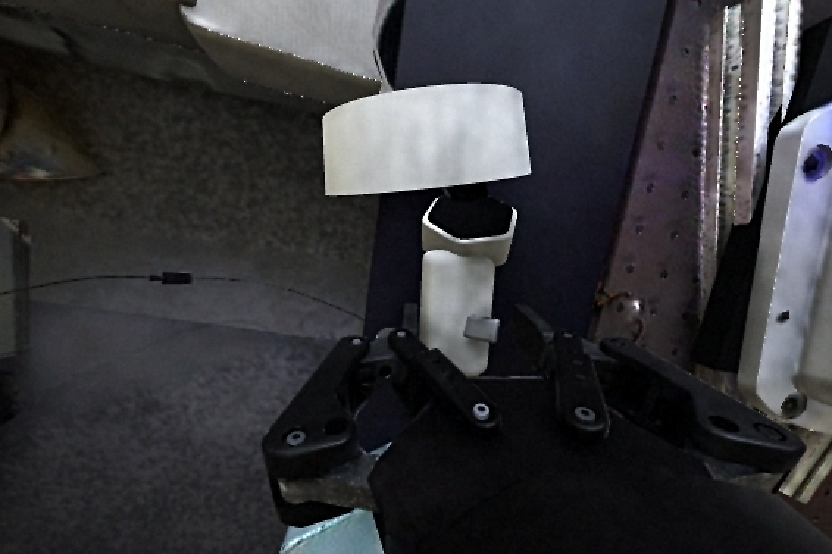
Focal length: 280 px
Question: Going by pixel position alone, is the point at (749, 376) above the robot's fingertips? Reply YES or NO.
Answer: NO

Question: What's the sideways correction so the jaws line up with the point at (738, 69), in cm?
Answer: 15.4 cm right

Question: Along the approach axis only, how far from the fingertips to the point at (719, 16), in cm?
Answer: 4.6 cm

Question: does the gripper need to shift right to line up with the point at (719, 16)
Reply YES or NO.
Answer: YES

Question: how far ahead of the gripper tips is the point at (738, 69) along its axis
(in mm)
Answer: 36 mm

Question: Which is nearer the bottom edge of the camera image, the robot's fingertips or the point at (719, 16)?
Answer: the robot's fingertips

